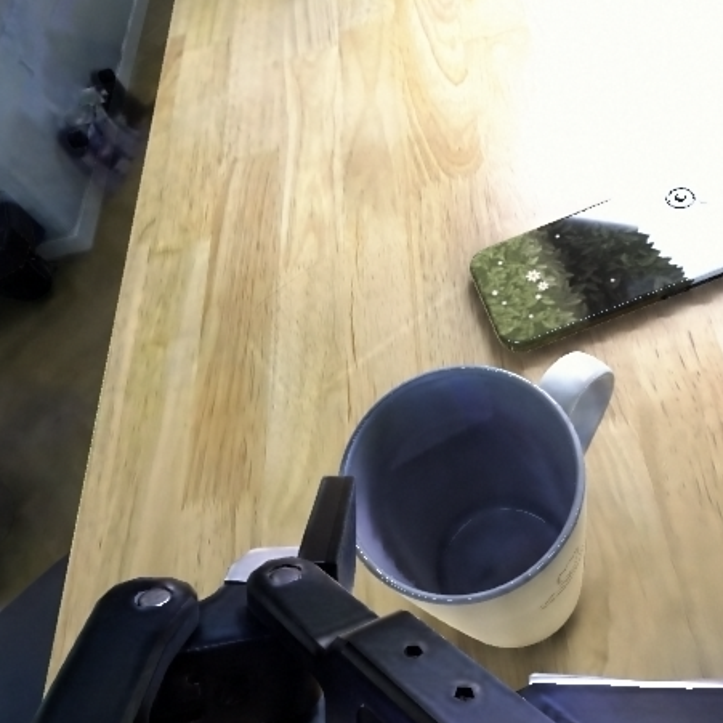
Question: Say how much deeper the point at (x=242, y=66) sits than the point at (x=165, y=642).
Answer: 0.530 m more distance.

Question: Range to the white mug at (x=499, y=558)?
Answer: The depth is 0.339 m.

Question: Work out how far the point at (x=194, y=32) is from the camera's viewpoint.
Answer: Around 0.680 m.

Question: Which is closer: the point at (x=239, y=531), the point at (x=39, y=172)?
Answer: I'd say the point at (x=239, y=531).

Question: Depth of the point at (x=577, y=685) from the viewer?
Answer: 0.091 m.

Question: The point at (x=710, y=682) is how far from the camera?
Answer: Approximately 0.091 m.

